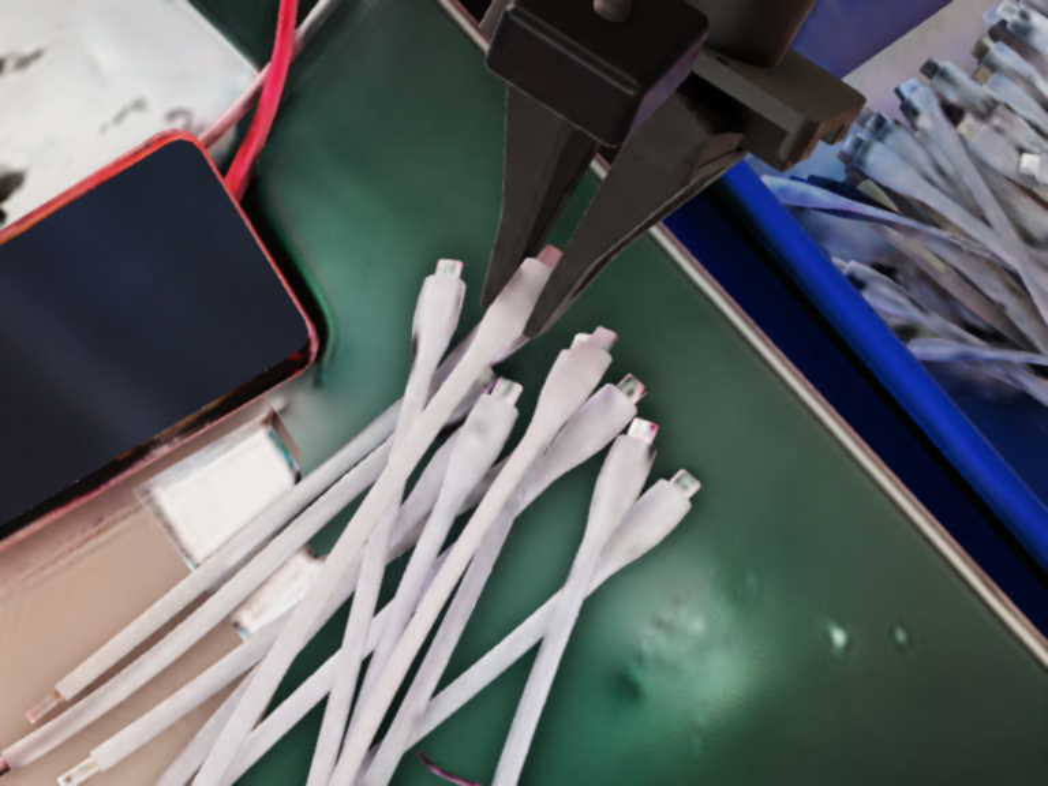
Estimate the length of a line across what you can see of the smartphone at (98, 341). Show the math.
Actual size ≈ 8.0 cm
Edges: (23, 215), (166, 453)
Size in the image = √((166 − 23)² + (453 − 215)²) = 278 px
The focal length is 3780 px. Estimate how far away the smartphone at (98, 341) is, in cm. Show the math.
Depth = focal length × actual size ÷ size in the image = 3780 × 8.0 ÷ 278 = 108.8 cm
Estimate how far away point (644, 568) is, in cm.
107.8
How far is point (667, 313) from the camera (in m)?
1.105
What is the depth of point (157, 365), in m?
1.077
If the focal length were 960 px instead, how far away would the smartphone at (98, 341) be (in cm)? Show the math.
Depth = focal length × actual size ÷ size in the image = 960 × 8.0 ÷ 278 = 27.6 cm
